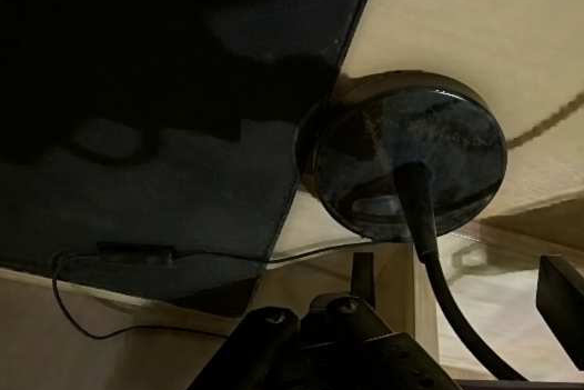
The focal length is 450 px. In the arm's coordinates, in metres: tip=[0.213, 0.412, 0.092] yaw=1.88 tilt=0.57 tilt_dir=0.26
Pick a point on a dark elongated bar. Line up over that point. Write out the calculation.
Dark elongated bar: at (158, 259)
Spot straight below the gripper: (435, 97)
Offset right in the image: about -0.207 m
Offset up in the image: about -0.159 m
Image right, in the arm's axes = (cos(yaw), sin(yaw)) = (cos(1.88), sin(1.88)) = (-0.304, 0.953)
Image up, in the arm's axes = (-sin(yaw), cos(yaw)) = (-0.953, -0.304)
Move = offset right * image right + offset up * image up = -0.207 * (-0.304, 0.953) + (-0.159) * (-0.953, -0.304) = (0.214, -0.149) m
New position = tip + move = (0.213, 0.412) + (0.214, -0.149) = (0.427, 0.263) m
Distance to move = sqrt(0.214^2 + (-0.149)^2) = 0.261 m
Already lined up (within 0.02 m)? 0.261 >= 0.02, so no
